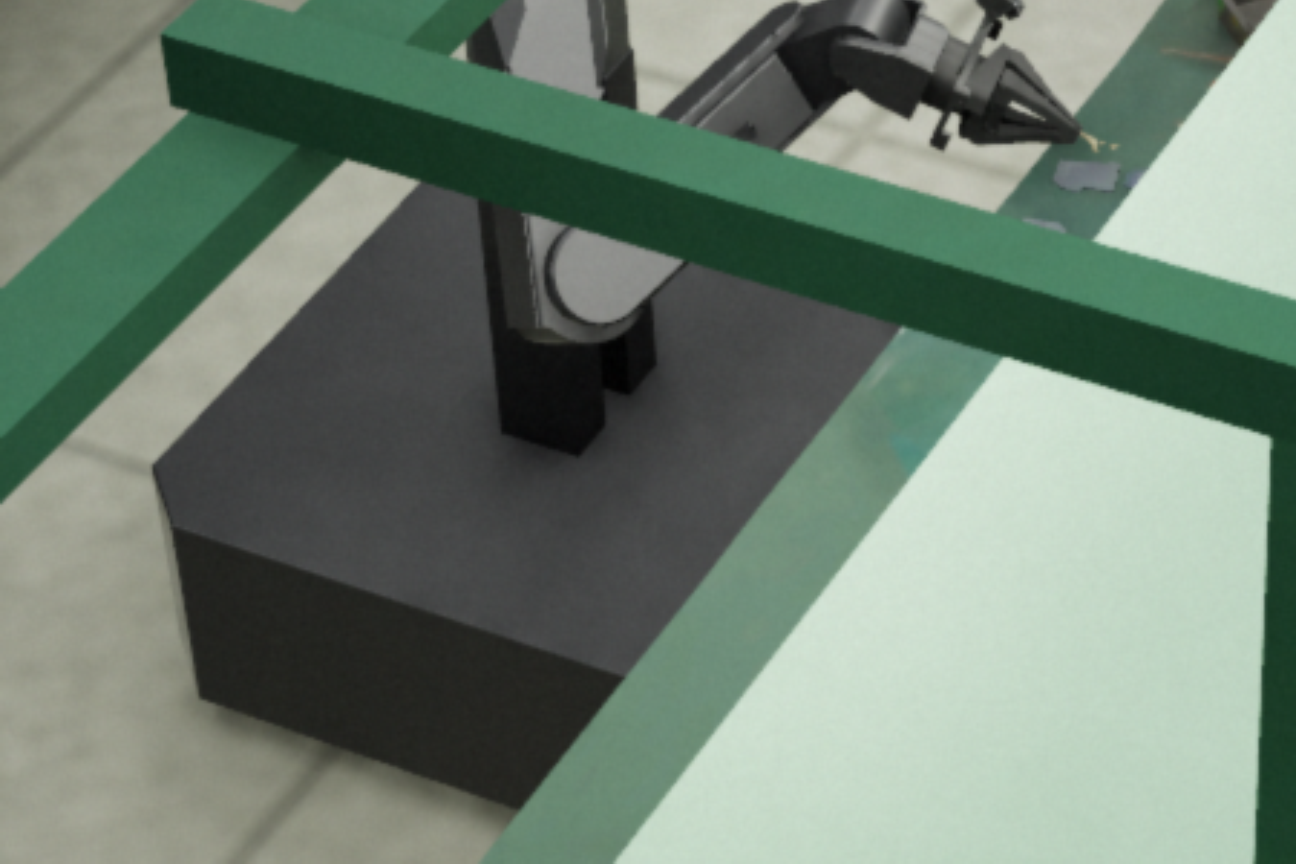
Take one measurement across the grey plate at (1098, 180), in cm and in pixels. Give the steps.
Actual size ≈ 4.8 cm
Opposite edges: (1054, 177), (1116, 177)
Apparent size = 1116 - 1054 = 62 px
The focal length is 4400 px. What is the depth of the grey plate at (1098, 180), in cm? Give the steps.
Depth = focal length * actual size / apparent size = 4400 * 4.8 / 62 = 340.6 cm
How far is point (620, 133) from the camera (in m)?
1.897
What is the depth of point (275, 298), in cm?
450.9
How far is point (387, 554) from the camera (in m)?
3.811
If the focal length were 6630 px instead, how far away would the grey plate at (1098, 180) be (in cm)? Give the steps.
Depth = focal length * actual size / apparent size = 6630 * 4.8 / 62 = 513.3 cm
